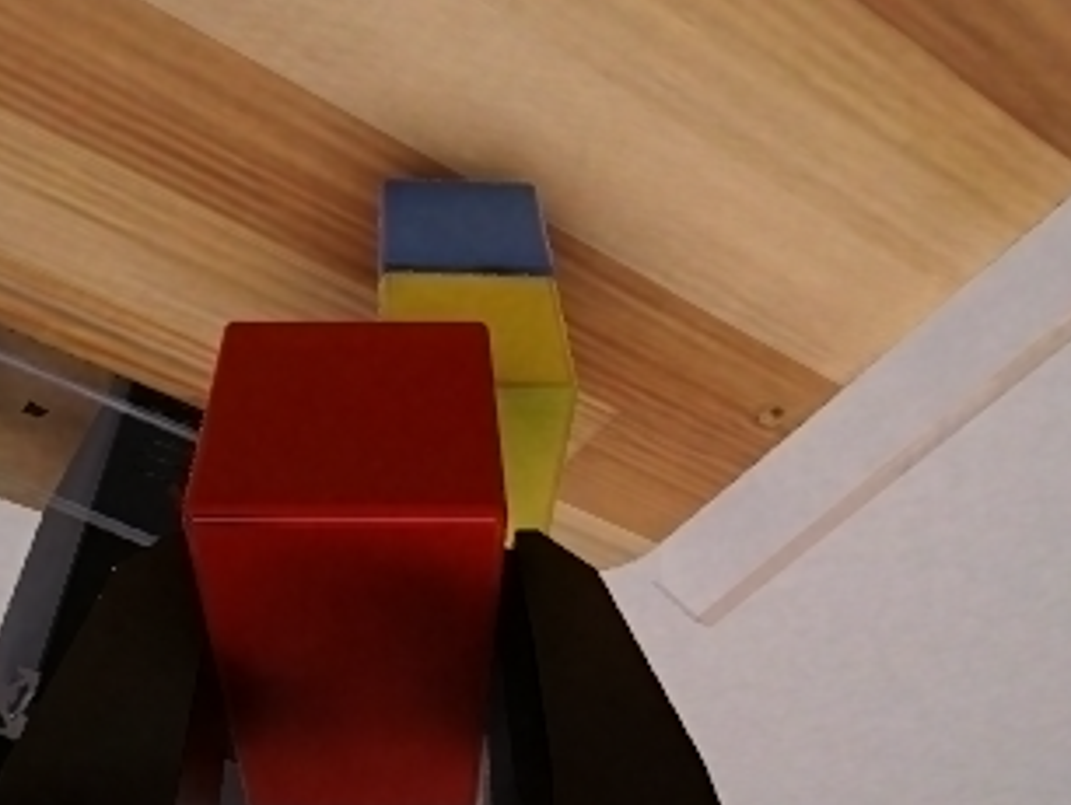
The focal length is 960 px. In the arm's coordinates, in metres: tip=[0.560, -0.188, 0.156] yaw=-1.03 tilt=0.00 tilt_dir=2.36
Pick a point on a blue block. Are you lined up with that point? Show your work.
Blue block: at (474, 225)
Going straight down, the gripper lands at: (373, 228)
Gap right in the picture ≈ 0.018 m
Gap up in the picture ≈ 0.011 m
Picture right, in the arm's axes = (cos(yaw), sin(yaw)) = (cos(-1.03), sin(-1.03)) = (0.515, -0.857)
Picture up, in the arm's axes = (-sin(yaw), cos(yaw)) = (0.857, 0.515)
Move = gap right × picture right + gap up × picture up = 0.018 × (0.515, -0.857) + 0.011 × (0.857, 0.515) = (0.019, -0.010) m
Goal = tip + move = (0.560, -0.188) + (0.019, -0.010) = (0.579, -0.198) m
Distance to move = √(0.019² + (-0.010)²) = 0.021 m
Lined up (within 0.02 m)? 0.021 ≥ 0.02, so no
